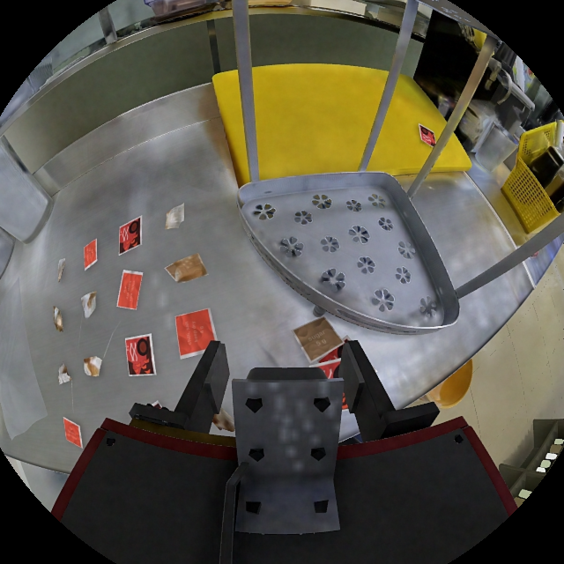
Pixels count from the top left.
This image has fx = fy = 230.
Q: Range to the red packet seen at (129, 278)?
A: Close to 27.8 centimetres.
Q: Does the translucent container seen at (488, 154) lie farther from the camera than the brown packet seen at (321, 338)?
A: yep
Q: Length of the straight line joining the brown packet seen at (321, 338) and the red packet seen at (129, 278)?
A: 27.9 centimetres
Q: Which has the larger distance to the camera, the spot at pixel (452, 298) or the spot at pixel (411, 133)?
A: The spot at pixel (411, 133).
